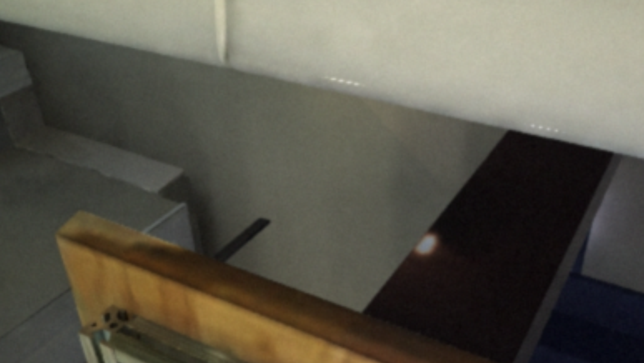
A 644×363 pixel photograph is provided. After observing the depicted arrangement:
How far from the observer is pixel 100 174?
1.710 metres

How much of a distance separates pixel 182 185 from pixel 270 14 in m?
1.525

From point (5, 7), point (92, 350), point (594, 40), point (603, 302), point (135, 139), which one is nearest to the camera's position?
point (594, 40)

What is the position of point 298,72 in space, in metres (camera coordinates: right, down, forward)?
(-0.006, -0.030, 0.187)

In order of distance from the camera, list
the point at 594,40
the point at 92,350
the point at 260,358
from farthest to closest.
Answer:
the point at 92,350 → the point at 260,358 → the point at 594,40

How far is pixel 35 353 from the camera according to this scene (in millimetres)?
1302

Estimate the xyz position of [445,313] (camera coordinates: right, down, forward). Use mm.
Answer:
(89, 95, 481)

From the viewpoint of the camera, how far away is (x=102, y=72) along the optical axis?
169.5 cm

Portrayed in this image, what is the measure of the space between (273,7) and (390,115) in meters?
1.128

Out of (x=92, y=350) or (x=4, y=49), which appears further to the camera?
(x=4, y=49)

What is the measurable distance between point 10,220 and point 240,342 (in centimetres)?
124.3

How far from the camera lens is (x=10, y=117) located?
5.998 feet

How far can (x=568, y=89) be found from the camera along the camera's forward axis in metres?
0.149

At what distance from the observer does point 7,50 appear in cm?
181.7

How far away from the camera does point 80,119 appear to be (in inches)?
72.15

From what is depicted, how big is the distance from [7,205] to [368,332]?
4.575 ft

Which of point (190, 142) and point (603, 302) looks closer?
point (603, 302)

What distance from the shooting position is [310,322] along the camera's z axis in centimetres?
44.1

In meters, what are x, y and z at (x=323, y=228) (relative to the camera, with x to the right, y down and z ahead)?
(0.005, 0.108, 1.538)

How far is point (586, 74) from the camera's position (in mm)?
146

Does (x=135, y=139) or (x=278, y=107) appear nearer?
(x=278, y=107)

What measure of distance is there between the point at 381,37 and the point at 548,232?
1.441 ft
